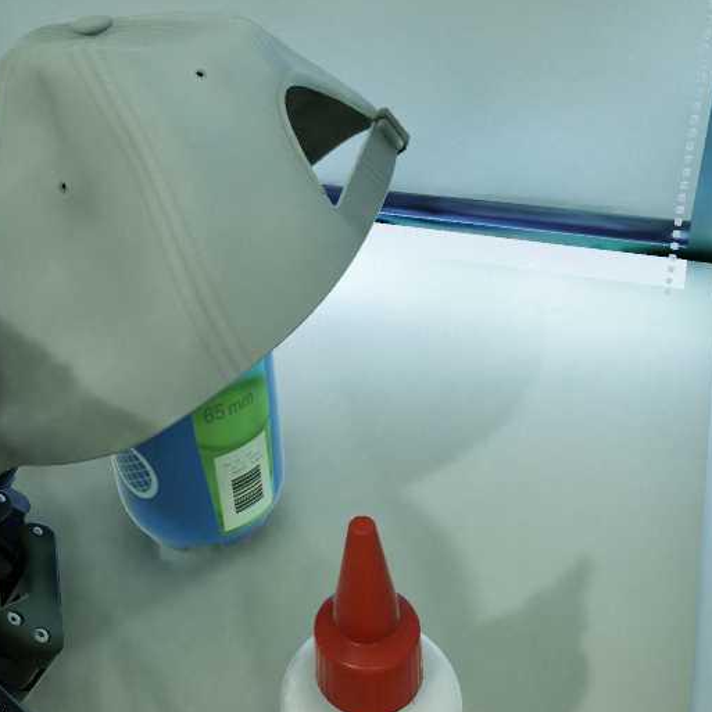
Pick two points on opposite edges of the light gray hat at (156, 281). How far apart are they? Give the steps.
True size ≈ 15.4 cm
Endpoints: (113, 455), (226, 10)
Size in pixels = √((226 - 113)² + (455 - 10)²) = 459 px
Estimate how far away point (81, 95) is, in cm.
24.6
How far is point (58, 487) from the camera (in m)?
0.407
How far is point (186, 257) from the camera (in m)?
0.227
